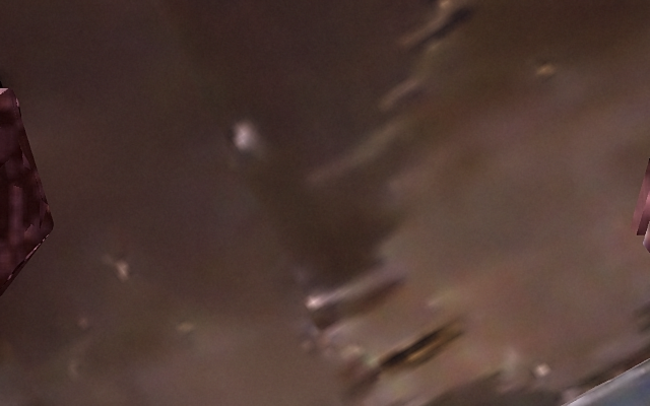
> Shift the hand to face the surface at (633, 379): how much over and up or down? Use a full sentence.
To point right at the surface at (633, 379), I need to shift 92 millimeters to the right and 105 millimeters down.
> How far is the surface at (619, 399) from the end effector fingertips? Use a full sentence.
Right now, the surface at (619, 399) is 154 millimeters from the gripper tips.
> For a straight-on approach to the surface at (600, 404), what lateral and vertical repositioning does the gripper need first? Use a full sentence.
The sideways and vertical offset from the gripper's axis to the surface at (600, 404) is 82 millimeters to the right and 113 millimeters down.
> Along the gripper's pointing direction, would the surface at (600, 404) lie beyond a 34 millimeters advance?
yes
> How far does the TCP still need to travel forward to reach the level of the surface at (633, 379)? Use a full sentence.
Only counting the approach direction, the surface at (633, 379) is forward of the fingertip plane by 62 millimeters.
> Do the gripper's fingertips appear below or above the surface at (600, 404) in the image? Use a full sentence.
The gripper's fingertips appear above the surface at (600, 404) in the image.
